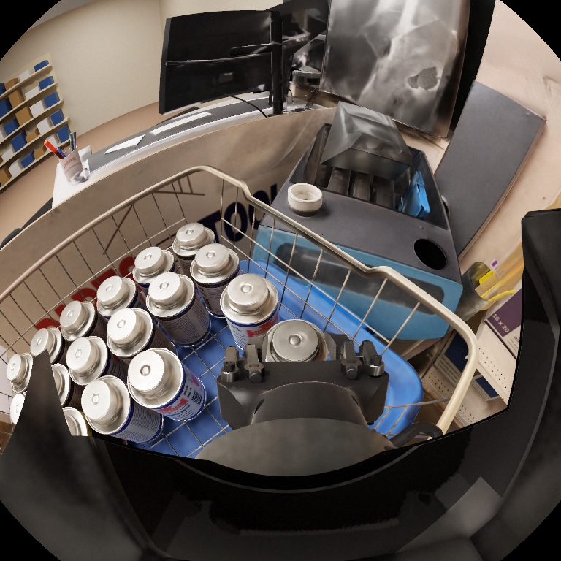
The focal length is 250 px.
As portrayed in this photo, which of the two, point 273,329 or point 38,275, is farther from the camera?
point 38,275

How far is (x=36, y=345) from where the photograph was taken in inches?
8.15

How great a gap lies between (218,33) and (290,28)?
38.5cm

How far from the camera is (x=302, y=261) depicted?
18.63 inches

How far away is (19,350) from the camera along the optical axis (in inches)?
22.40

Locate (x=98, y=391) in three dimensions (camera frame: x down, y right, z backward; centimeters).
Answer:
(11.1, -18.2, -18.0)

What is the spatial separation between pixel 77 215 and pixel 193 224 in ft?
1.764

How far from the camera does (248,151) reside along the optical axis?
83.8 centimetres

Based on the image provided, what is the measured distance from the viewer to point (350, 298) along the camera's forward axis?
45.8 centimetres

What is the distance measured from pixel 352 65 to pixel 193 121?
0.756 meters

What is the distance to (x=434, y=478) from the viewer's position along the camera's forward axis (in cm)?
1.1

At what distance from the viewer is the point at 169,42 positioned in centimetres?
47.9

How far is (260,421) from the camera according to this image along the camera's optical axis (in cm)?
7.8

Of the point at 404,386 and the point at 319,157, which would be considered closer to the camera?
the point at 404,386

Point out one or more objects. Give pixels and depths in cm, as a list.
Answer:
- wire basket (472, 353): 14.7 cm
- grey angular cover (378, 142): 51.6 cm
- silver top can (169, 302): 26.2 cm
- long dark grey panel (505, 141): 46.0 cm
- silver lid can (177, 387): 20.9 cm

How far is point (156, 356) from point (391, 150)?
2.125ft

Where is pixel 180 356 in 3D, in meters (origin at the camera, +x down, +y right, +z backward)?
(0.114, -0.152, -0.339)
